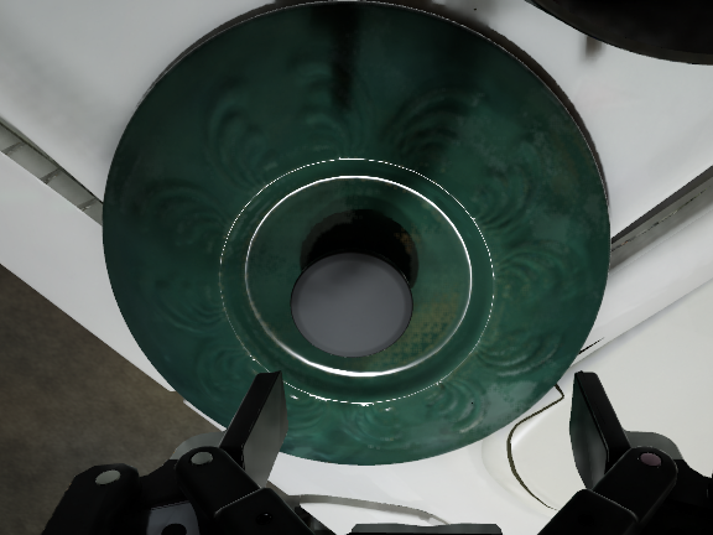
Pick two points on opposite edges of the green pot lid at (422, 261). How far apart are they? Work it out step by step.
Real size ≈ 23.5 cm
Opposite edges: (125, 129), (589, 335)
Apparent size = √((589 − 125)² + (335 − 129)²) = 508 px
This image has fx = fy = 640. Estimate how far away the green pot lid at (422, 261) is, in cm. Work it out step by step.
Depth = focal length × real size ÷ apparent size = 640 × 23.5 ÷ 508 = 29.6 cm
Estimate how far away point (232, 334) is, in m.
0.30
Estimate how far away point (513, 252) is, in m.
0.28
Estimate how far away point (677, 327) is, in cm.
32.6
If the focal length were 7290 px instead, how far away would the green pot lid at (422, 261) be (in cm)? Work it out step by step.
Depth = focal length × real size ÷ apparent size = 7290 × 23.5 ÷ 508 = 337.2 cm
